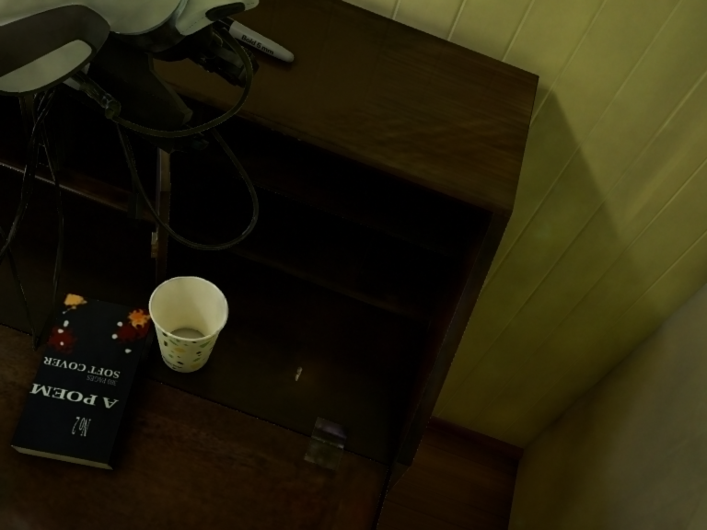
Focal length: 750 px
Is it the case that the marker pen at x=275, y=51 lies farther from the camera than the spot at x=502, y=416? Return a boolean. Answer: False
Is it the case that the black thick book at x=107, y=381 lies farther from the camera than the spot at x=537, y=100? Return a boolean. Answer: False
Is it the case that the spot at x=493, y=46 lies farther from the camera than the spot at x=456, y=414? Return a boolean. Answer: False
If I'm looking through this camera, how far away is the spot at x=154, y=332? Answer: It's about 94.7 centimetres away.
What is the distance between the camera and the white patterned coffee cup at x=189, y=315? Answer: The depth is 94.4 centimetres.
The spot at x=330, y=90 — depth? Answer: Approximately 91.9 centimetres.
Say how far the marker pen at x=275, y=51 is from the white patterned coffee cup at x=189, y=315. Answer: That's roughly 34.4 centimetres.
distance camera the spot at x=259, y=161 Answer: Around 98.7 centimetres.
